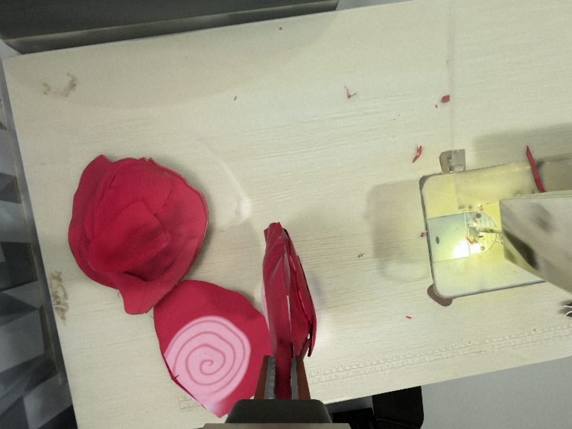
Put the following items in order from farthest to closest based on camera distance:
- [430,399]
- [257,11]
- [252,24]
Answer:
[430,399], [257,11], [252,24]

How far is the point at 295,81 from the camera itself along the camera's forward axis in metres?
0.29

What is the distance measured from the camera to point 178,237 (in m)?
0.27

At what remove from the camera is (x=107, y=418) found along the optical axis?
30.2 centimetres

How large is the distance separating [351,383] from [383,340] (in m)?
0.08

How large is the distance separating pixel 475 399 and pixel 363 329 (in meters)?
1.46

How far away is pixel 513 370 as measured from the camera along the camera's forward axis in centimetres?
114.0

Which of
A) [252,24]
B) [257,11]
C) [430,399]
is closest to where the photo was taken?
[252,24]

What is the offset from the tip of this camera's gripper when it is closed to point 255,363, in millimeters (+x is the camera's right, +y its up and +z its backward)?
(-40, -110, -167)

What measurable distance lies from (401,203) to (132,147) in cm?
37.5

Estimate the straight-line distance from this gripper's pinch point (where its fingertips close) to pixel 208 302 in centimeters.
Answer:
19.7

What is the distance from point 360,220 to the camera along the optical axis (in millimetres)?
302

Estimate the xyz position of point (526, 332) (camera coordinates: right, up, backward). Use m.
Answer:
(0.350, -0.172, -0.316)

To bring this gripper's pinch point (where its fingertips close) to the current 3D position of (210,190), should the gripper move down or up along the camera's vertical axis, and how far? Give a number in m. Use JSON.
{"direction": "up", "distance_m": 0.123}

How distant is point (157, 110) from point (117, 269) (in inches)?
8.20

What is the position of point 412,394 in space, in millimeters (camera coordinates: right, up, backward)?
(469, -664, -800)

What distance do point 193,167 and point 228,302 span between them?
0.619 ft

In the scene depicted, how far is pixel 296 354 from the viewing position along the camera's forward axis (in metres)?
0.15

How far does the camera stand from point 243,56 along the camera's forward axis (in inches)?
11.41

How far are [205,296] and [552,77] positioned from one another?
22.37 inches

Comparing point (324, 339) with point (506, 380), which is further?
point (506, 380)

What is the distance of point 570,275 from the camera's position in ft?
0.60

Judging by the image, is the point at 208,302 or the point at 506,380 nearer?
the point at 208,302

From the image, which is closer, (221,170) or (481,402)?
(221,170)

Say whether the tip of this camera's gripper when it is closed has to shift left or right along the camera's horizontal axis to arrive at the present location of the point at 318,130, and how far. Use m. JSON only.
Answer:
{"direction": "right", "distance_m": 0.046}

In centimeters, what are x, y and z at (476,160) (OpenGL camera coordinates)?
(26.7, 7.6, -30.4)

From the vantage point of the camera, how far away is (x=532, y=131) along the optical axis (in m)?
0.30
